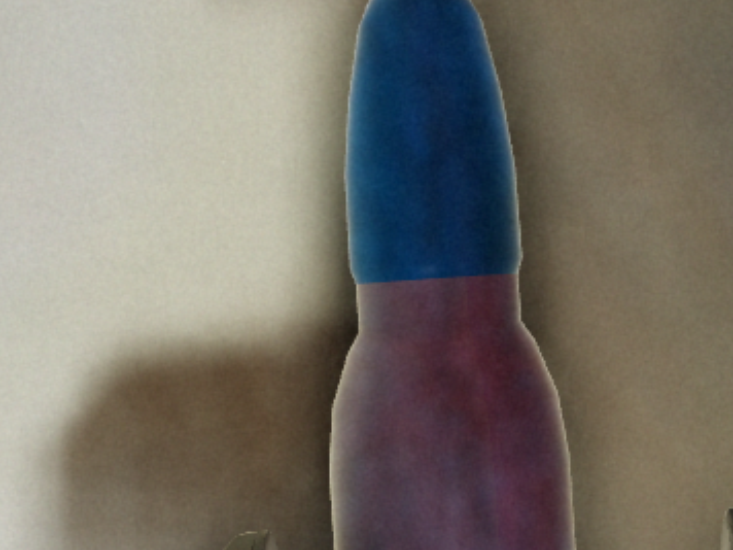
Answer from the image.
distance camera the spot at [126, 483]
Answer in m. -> about 0.113m
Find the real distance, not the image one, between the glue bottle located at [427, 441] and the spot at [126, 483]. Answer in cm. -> about 3.7cm
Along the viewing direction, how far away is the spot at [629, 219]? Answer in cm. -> about 11.8cm
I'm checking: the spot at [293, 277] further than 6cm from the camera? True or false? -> true
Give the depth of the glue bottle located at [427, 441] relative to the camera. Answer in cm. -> about 9.3cm
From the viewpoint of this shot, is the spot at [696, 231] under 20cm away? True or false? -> true
